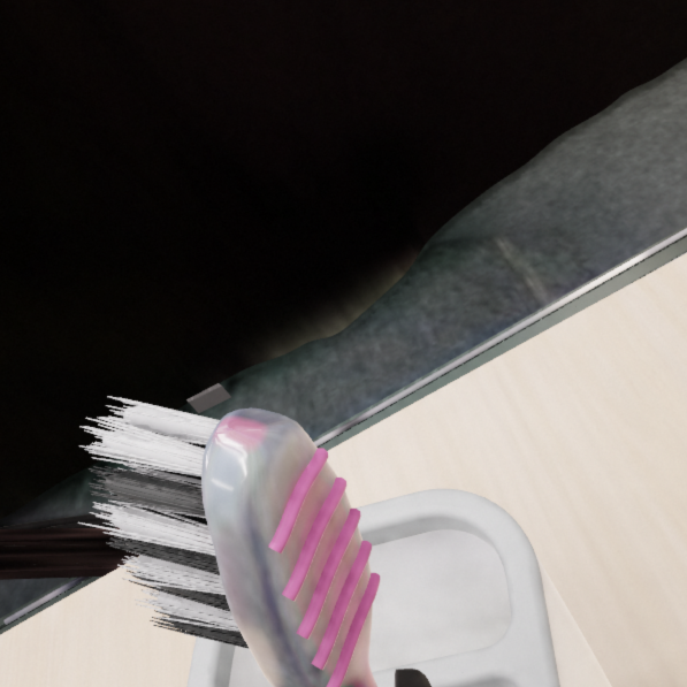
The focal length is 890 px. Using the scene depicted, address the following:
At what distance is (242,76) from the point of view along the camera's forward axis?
113.2 centimetres

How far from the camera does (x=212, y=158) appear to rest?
45.50 inches

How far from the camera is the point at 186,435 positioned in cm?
6.7

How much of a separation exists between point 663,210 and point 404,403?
477 mm

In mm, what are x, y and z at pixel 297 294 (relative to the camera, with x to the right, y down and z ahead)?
(-68, -78, 1331)

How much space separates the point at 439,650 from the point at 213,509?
194 millimetres

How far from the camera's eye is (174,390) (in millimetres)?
1429

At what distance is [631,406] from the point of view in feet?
1.061

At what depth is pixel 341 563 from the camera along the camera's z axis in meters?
0.074

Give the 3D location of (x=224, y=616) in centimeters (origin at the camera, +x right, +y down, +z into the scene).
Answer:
(-0.9, 2.1, 7.5)

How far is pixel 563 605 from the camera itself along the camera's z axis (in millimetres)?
192

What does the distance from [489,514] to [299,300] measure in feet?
3.813

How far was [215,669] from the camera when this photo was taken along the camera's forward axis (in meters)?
0.198

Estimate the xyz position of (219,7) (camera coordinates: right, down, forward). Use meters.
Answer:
(-0.158, -0.426, 1.080)

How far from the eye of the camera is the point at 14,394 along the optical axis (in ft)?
4.397
